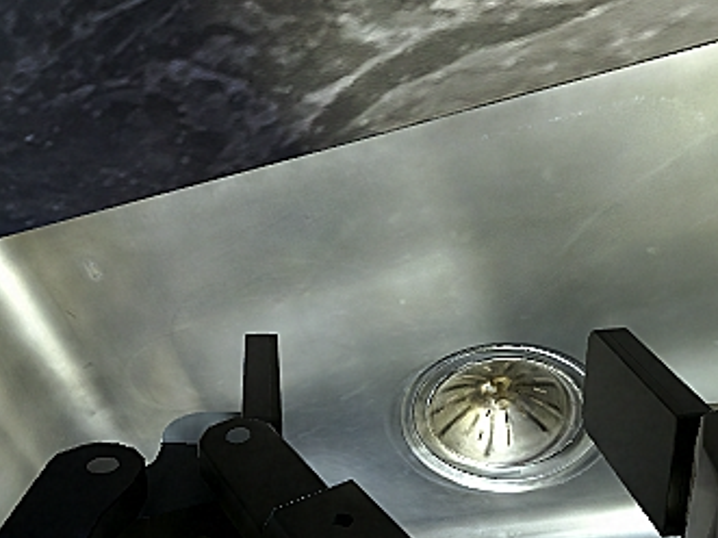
deeper of the point at 103,421 and the point at 66,502: The point at 103,421.
camera-to-point at 434,50 distance: 22.2 cm.
measured depth of the sink strainer at 526,424: 53.3 cm.
measured depth of the point at 712,458: 11.7 cm.
